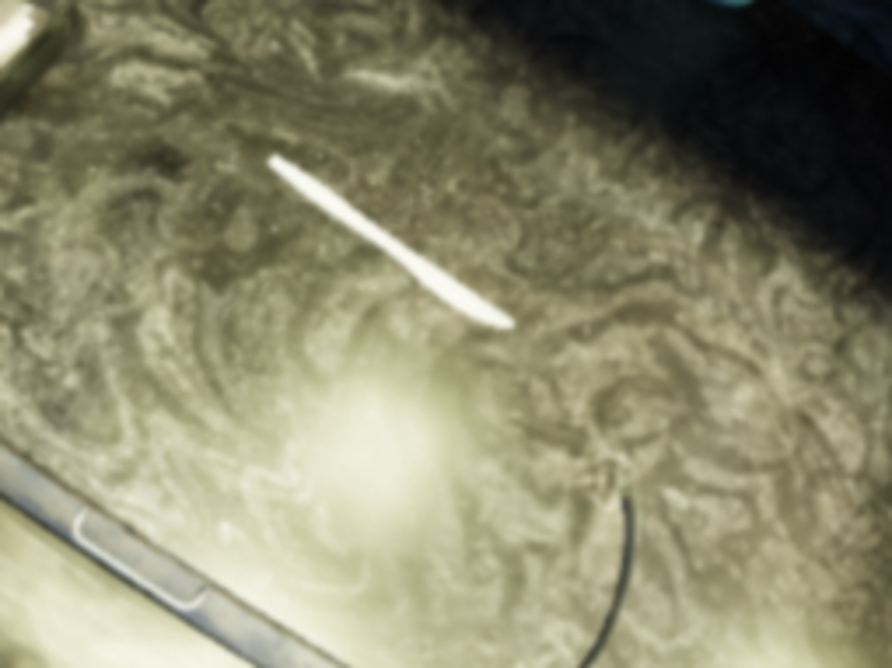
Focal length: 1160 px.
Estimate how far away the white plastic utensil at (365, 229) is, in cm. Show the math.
True size ≈ 18.6 cm
Endpoints: (269, 161), (504, 328)
Size in the image = √((504 − 269)² + (328 − 161)²) = 288 px
Depth = focal length × true size / size in the image = 1160 × 18.6 / 288 = 74.9 cm
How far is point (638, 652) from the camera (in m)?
0.698
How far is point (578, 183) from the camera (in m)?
0.778
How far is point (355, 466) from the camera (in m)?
0.693
